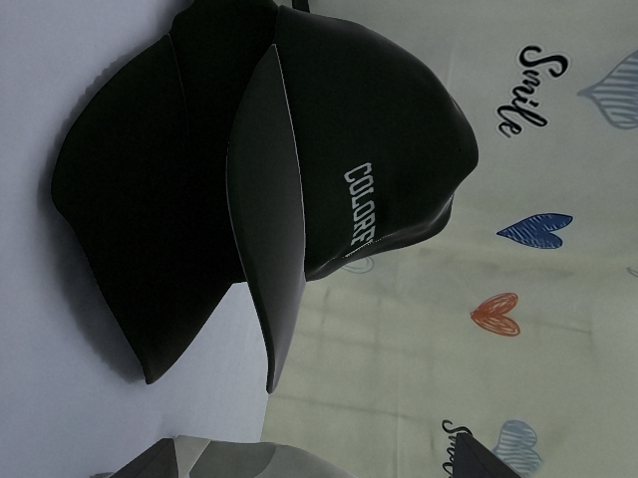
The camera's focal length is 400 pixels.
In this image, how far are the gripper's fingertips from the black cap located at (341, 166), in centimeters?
15
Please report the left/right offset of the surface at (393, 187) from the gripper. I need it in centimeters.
right 4
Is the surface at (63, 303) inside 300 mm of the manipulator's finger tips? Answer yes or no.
Yes
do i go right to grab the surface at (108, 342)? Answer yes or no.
No
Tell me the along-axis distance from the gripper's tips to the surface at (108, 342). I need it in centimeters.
8
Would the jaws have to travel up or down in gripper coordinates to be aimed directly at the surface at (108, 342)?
down
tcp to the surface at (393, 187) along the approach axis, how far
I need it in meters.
0.16
